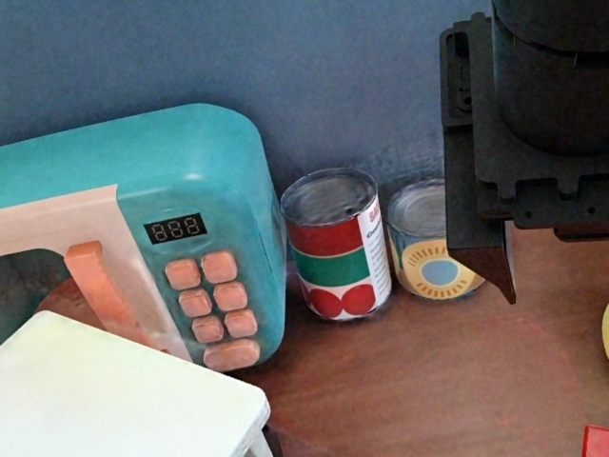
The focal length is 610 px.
How much further from the camera does point column 503, row 163 appear to be than point column 548, row 98?
A. 3.1 cm
B. 6.0 cm
C. 11.4 cm
A
whats closer to the camera point column 409, row 206 or point column 512, row 367
A. point column 512, row 367
B. point column 409, row 206
A
Point column 403, row 160 vs point column 561, row 165, which is nearer the lens?
A. point column 403, row 160
B. point column 561, row 165
B
Is point column 520, row 370 out past 90 cm from the camera?
A. No
B. Yes
A
What is the true 3D distance from point column 503, row 163 to point column 548, row 98?
A. 5.1 cm
B. 3.6 cm
B
Between point column 403, row 160 and point column 561, row 165, what's the distance?
A. 13.3 cm
B. 40.4 cm
C. 70.4 cm
D. 23.1 cm
D
